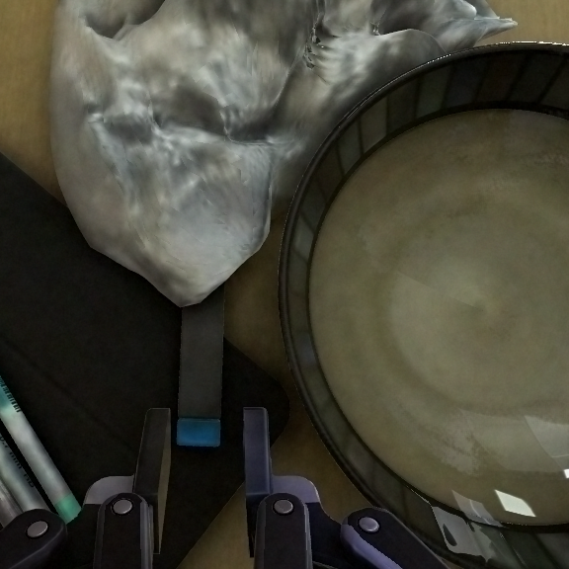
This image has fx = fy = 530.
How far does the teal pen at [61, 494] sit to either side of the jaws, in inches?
I'd say 2.3 inches left.
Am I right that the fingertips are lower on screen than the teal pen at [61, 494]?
No.
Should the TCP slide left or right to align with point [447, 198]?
I'm going with right.
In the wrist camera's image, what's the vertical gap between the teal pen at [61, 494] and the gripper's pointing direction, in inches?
Shift 2.0 inches down to line up.
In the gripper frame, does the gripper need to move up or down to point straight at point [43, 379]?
It's down.
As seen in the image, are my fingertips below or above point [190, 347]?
In the image, the fingertips are below point [190, 347].
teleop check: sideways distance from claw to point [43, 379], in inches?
Around 2.8 inches left.
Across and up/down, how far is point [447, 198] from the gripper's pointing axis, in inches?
It's 4.4 inches right and 2.1 inches up.
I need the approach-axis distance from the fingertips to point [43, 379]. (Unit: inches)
2.3 inches or so.
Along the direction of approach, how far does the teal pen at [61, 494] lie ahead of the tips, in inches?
It's 1.1 inches.
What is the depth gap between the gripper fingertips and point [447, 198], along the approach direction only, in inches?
That'd be 4.1 inches.
